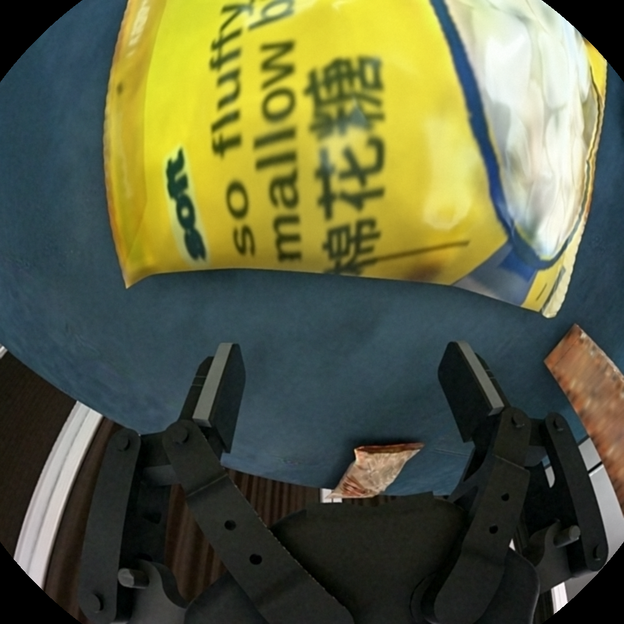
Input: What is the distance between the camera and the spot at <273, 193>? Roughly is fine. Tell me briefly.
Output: Roughly 0.07 metres from the viewpoint.
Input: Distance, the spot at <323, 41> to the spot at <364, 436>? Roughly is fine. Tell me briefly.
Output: 0.25 metres
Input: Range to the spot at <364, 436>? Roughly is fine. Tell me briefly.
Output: 0.22 metres from the camera.
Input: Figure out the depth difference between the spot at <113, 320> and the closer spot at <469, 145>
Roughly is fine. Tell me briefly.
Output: Looks like 0.09 metres.
